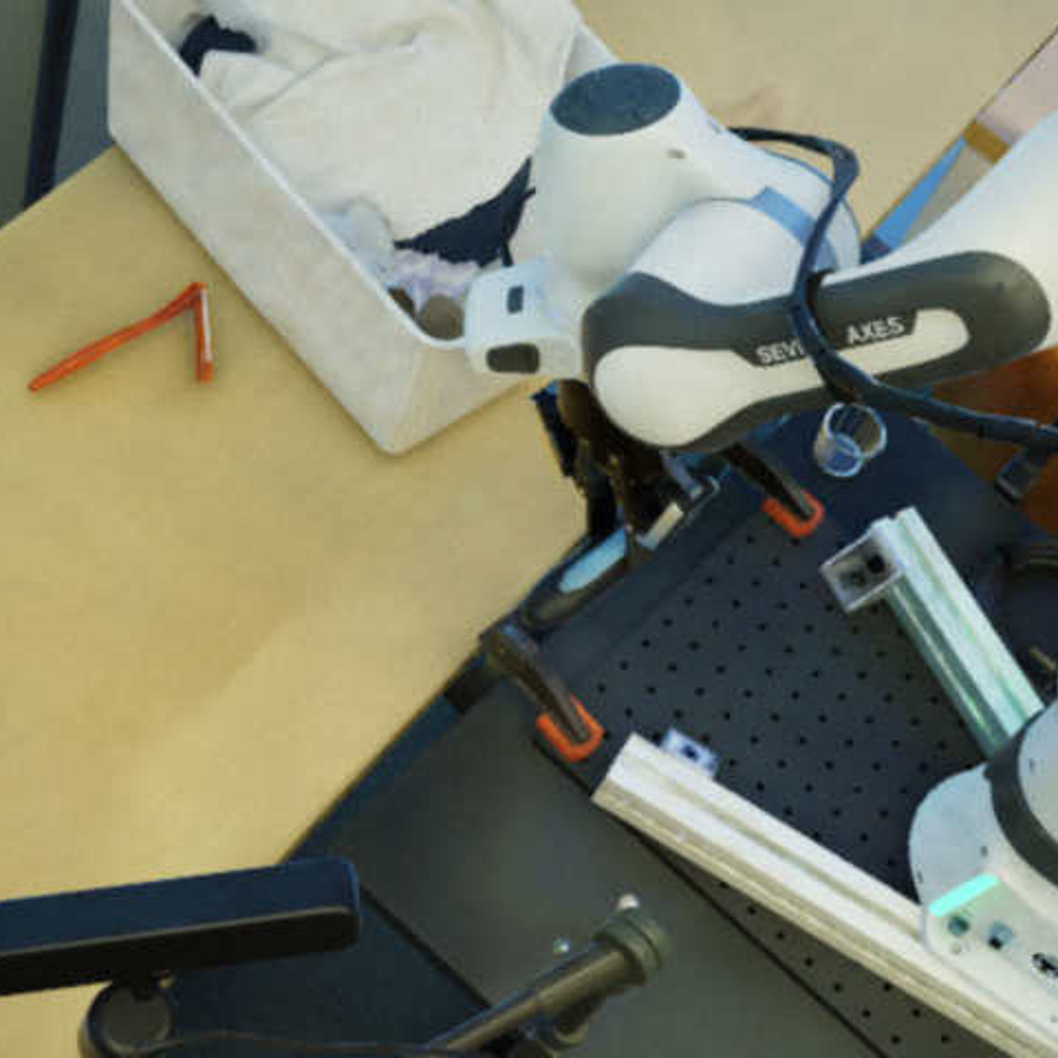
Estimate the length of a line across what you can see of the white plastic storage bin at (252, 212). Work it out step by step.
Physical size ≈ 37.0 cm
Opposite edges: (110, 25), (460, 418)
Size in the image = √((460 - 110)² + (418 - 25)²) = 526 px
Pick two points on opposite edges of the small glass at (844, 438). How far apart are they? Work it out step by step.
Physical size ≈ 5.8 cm
Opposite edges: (819, 464), (872, 411)
Size in the image = √((872 - 819)² + (464 - 411)²) = 75 px
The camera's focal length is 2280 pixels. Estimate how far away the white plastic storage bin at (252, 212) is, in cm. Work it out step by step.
Distance = focal length × physical size / size in the image = 2280 × 37.0 / 526 = 160.4 cm
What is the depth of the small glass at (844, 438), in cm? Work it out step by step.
Distance = focal length × physical size / size in the image = 2280 × 5.8 / 75 = 176.3 cm
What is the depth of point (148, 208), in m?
1.693
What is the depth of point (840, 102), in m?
1.976
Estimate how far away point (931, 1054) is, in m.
1.512
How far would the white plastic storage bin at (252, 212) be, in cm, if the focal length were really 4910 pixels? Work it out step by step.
Distance = focal length × physical size / size in the image = 4910 × 37.0 / 526 = 345.4 cm
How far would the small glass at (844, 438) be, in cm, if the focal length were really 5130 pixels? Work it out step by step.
Distance = focal length × physical size / size in the image = 5130 × 5.8 / 75 = 396.7 cm
